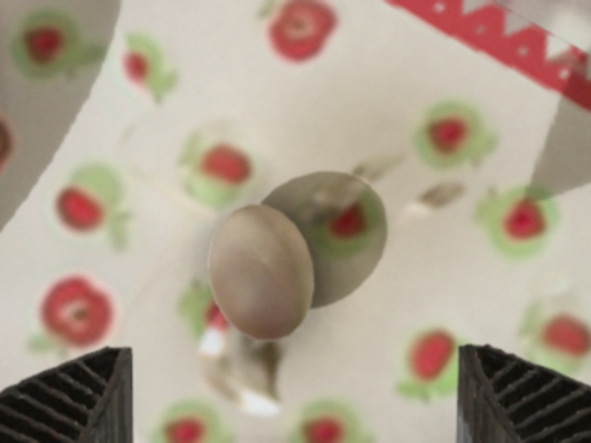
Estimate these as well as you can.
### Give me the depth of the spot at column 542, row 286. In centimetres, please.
22.4 cm

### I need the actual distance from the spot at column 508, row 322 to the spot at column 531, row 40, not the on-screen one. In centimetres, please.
6.8 cm

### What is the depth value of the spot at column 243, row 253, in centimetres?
20.4 cm

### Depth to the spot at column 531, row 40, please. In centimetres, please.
22.7 cm

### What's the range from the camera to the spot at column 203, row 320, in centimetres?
22.2 cm

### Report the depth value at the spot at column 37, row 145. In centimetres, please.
22.3 cm

